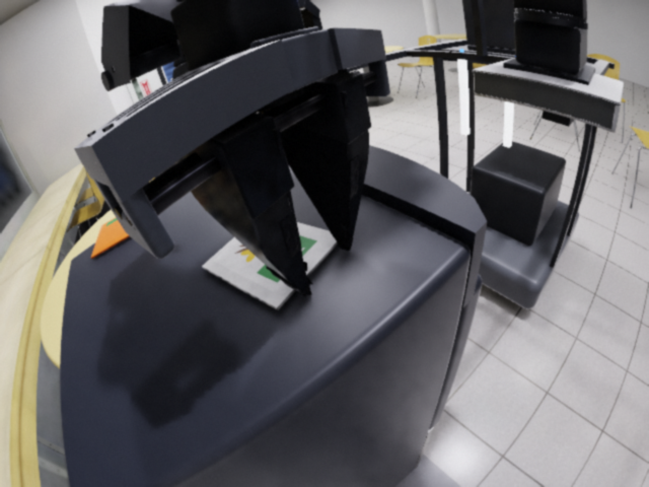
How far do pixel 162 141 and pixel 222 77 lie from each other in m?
0.023

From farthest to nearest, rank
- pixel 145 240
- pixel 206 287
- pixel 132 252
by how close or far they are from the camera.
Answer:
1. pixel 132 252
2. pixel 206 287
3. pixel 145 240

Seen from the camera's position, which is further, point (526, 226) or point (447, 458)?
point (526, 226)

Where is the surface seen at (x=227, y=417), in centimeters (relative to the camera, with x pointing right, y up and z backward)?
(-4.3, -7.7, -11.6)

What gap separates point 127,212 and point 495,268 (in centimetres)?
127.5

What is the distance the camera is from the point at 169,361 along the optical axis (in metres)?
0.145

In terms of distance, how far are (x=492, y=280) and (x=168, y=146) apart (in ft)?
4.321

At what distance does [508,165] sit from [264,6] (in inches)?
51.61

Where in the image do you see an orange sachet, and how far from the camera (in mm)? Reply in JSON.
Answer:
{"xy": [112, 237], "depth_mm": 267}

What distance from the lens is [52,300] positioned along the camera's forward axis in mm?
670

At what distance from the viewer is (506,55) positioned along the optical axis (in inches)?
29.24

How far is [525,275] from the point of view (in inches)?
39.59

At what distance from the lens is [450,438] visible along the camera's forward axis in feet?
2.719

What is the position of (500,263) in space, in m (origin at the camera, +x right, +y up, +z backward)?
(0.708, -0.080, -1.088)

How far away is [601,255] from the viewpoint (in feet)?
3.872

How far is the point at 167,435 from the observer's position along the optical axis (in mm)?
111

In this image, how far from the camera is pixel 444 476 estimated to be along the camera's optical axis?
2.405 ft

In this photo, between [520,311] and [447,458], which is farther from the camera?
[520,311]
